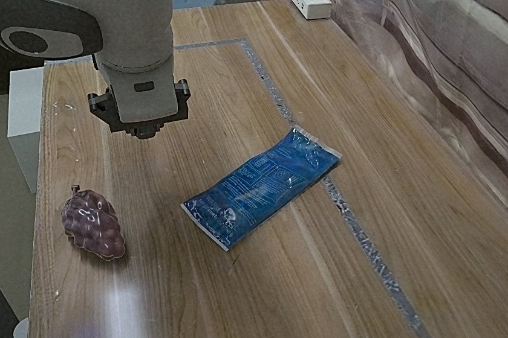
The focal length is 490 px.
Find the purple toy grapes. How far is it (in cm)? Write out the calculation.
Position in the image: (87, 212)
Edge pixels: (63, 208), (123, 237)
Span in the image = √((123 - 63)² + (237 - 208)²) = 67 px
Actual span ≈ 9.9 cm
Distance = focal length × actual span / span in the image = 490 × 9.9 / 67 = 72.4 cm
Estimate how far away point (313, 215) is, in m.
0.788
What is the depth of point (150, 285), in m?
0.675
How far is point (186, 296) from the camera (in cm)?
66.5
